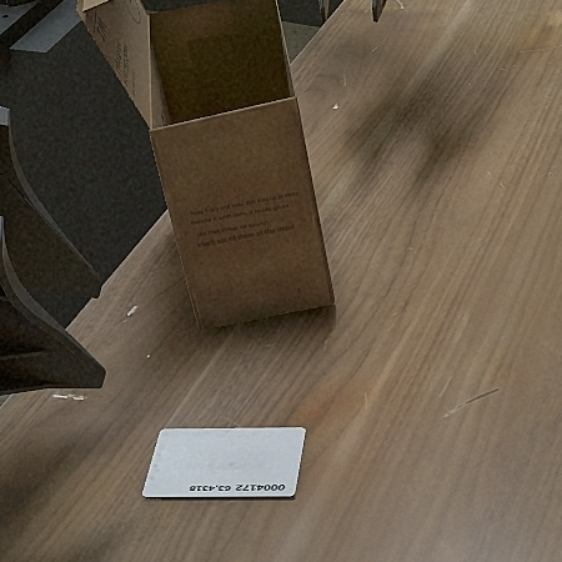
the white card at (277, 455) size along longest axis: 3.4 inches
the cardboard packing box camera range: 33.9 inches
